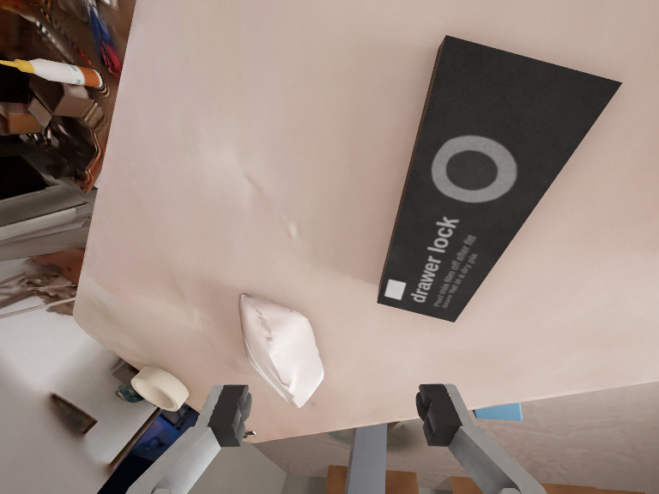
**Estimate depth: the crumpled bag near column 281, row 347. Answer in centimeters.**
17.7 centimeters

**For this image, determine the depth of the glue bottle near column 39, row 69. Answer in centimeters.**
67.5 centimeters

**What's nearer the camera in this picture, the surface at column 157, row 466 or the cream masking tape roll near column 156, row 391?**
The surface at column 157, row 466

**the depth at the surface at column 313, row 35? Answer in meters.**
0.116 meters

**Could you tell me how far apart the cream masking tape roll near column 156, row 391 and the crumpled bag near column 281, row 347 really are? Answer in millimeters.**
410 millimeters

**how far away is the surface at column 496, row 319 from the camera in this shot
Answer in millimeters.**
168 millimeters

